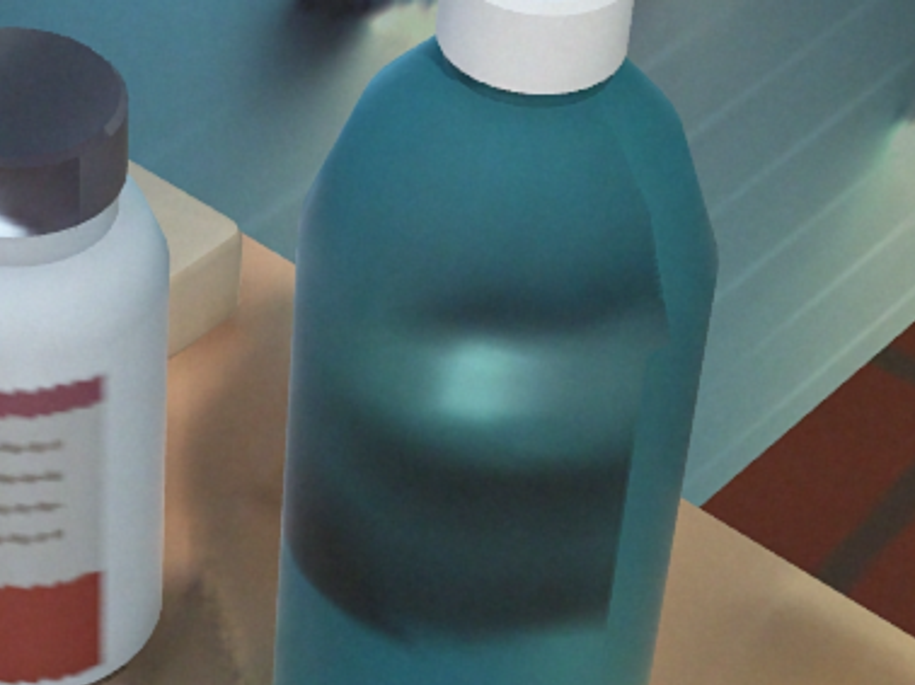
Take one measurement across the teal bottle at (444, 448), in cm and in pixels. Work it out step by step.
True span ≈ 7.4 cm
Edge pixels: (285, 430), (685, 476)
Apparent span = sqrt((685 - 285)^2 + (476 - 430)^2) = 403 px
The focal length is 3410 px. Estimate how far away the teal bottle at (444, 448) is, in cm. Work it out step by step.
Depth = focal length * true span / apparent span = 3410 * 7.4 / 403 = 62.6 cm
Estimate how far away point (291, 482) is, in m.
0.638
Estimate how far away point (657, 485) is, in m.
0.624
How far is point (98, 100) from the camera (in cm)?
62.9
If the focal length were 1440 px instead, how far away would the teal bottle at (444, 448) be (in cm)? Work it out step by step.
Depth = focal length * true span / apparent span = 1440 * 7.4 / 403 = 26.4 cm
